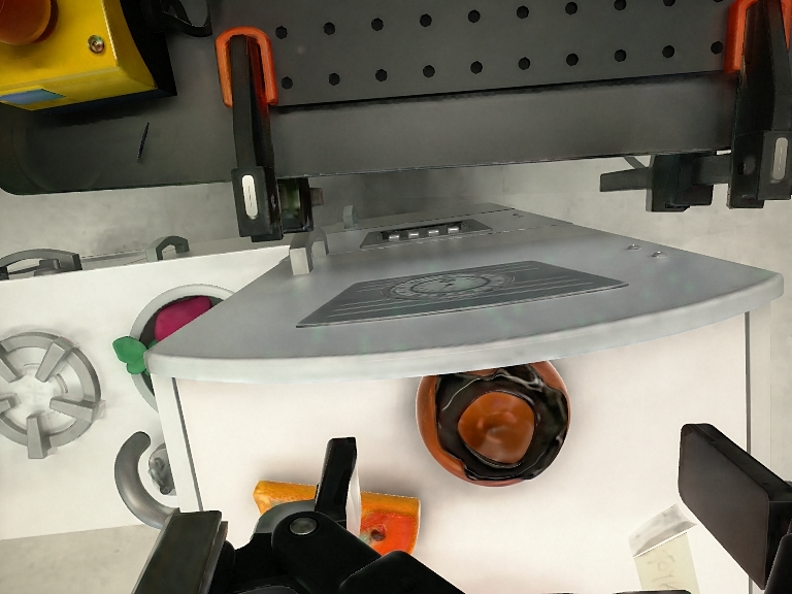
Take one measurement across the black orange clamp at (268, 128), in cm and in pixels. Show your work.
Real span ≈ 12.3 cm
Edges: (255, 27), (283, 233)
Apparent span = √((283 - 255)² + (233 - 27)²) = 208 px
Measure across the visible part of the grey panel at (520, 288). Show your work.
Real span ≈ 25.5 cm
Edges: (203, 313), (766, 269)
Apparent span = √((766 - 203)² + (313 - 269)²) = 565 px
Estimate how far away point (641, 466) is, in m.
0.246
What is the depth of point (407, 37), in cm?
30.4
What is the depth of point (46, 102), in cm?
29.4
